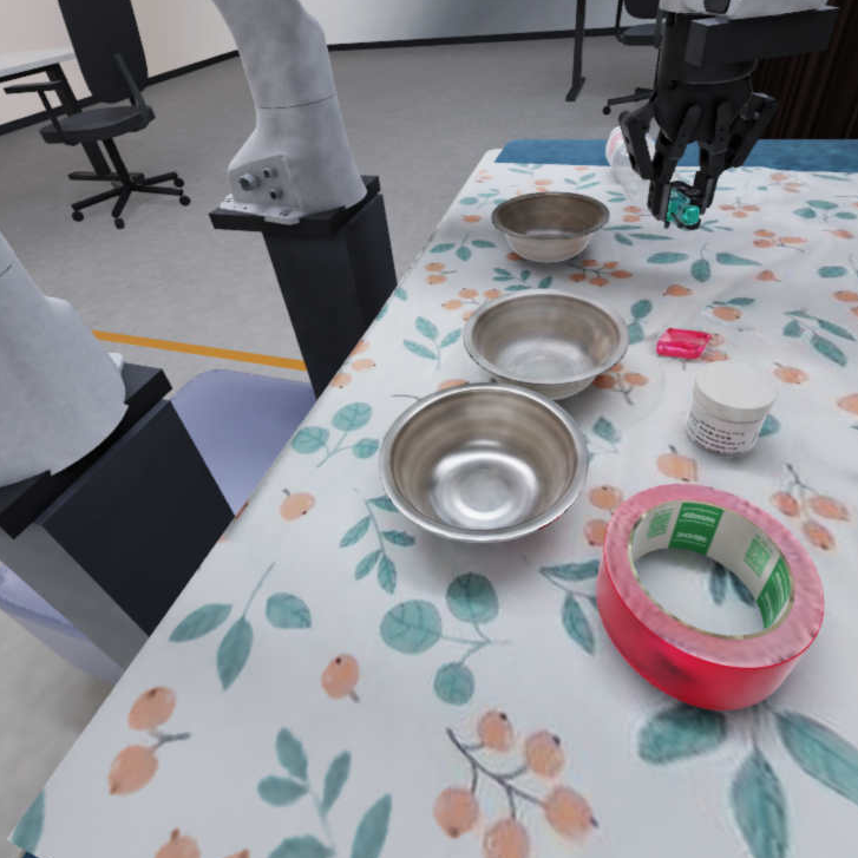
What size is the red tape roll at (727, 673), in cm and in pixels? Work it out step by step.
Actual span ≈ 11.1 cm
Edge pixels: (640, 675), (763, 509)
Span in the image = √((763 - 640)² + (675 - 509)²) = 207 px
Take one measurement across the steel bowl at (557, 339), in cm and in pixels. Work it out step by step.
Actual span ≈ 13.2 cm
Edge pixels: (471, 316), (618, 363)
Span in the image = √((618 - 471)² + (363 - 316)²) = 154 px
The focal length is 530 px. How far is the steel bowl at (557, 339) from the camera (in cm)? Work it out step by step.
Depth = focal length · actual span / span in the image = 530 · 13.2 / 154 = 45.4 cm
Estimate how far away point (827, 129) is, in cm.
104.5
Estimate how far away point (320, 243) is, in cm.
77.6
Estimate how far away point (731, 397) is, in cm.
35.5
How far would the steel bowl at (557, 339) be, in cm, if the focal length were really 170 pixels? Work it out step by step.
Depth = focal length · actual span / span in the image = 170 · 13.2 / 154 = 14.6 cm
